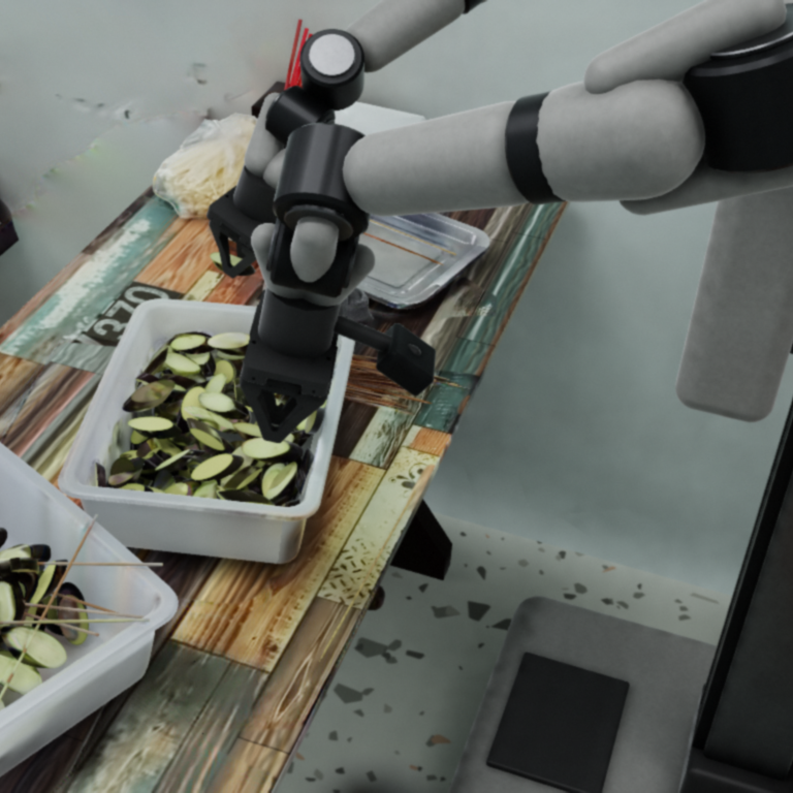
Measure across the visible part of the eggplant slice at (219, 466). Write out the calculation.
Real span ≈ 5.0 cm
Edges: (194, 479), (240, 456)
Span in the image = √((240 − 194)² + (479 − 456)²) = 51 px
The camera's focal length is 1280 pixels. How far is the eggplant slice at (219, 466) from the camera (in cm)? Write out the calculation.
Distance = focal length × real span / span in the image = 1280 × 5.0 / 51 = 125.5 cm
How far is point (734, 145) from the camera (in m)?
0.687
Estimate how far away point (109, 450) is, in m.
1.276
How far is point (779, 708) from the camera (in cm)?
147.2
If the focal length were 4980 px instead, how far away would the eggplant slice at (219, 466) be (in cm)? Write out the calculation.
Distance = focal length × real span / span in the image = 4980 × 5.0 / 51 = 488.2 cm
